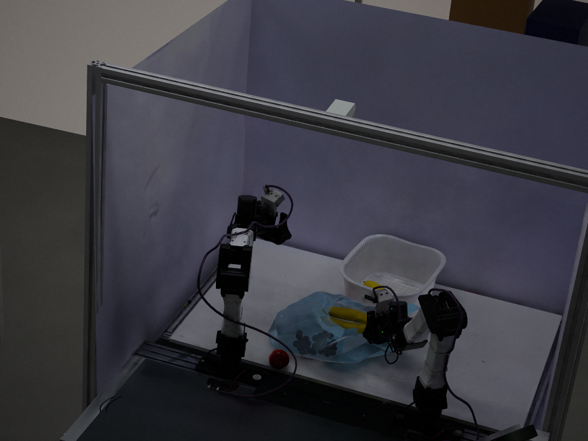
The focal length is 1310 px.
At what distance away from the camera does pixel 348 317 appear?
401.4cm

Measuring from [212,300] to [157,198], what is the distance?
0.520 metres

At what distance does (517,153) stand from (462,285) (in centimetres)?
53.3

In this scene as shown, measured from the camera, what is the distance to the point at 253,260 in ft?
14.676

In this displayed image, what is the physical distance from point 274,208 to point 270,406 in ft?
1.980

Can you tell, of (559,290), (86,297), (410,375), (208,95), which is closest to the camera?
(208,95)

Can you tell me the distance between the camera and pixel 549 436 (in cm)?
327.5

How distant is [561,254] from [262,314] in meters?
0.984

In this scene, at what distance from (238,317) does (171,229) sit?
16.79 inches

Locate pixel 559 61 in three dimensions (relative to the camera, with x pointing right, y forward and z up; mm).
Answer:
(798, 3949, 480)

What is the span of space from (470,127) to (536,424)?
0.952 m

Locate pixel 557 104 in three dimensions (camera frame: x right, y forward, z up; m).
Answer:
(0.805, 4.012, 0.354)

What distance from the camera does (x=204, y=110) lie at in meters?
4.045

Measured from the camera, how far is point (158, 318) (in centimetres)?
407.5

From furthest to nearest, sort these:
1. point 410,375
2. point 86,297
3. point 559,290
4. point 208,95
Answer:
1. point 559,290
2. point 410,375
3. point 86,297
4. point 208,95

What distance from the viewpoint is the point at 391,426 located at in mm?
3715

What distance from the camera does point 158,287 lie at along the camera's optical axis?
402.2 centimetres

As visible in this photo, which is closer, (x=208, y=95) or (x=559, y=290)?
(x=208, y=95)

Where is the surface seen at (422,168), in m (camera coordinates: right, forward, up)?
(0.417, 4.265, 0.169)

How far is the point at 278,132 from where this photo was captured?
172.85 inches

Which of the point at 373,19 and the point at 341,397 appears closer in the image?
the point at 341,397

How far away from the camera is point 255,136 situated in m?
4.427

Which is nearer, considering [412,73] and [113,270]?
[113,270]
